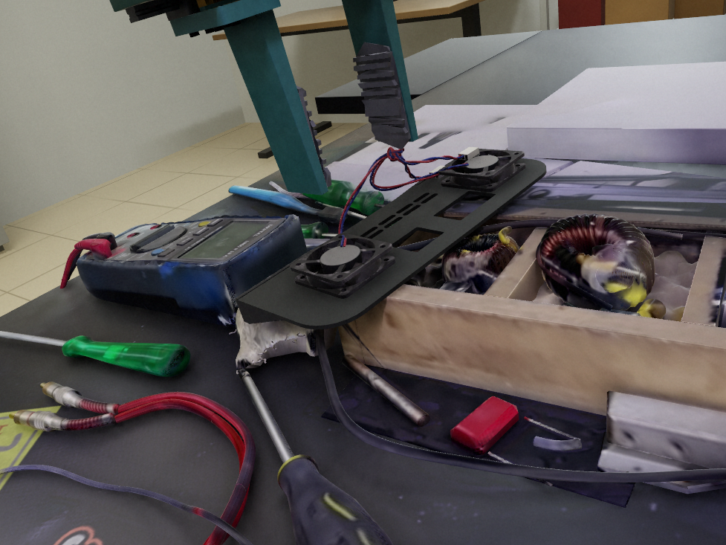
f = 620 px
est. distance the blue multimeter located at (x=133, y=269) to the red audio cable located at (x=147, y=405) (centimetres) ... 12
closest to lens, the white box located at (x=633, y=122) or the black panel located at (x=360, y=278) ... black panel
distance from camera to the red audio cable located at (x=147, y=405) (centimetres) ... 33
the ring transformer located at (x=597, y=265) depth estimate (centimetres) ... 28
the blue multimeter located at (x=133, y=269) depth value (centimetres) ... 42
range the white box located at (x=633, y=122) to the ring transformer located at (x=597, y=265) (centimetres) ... 30
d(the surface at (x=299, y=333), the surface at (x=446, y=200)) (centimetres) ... 12
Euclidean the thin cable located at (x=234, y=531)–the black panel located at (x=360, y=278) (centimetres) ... 14
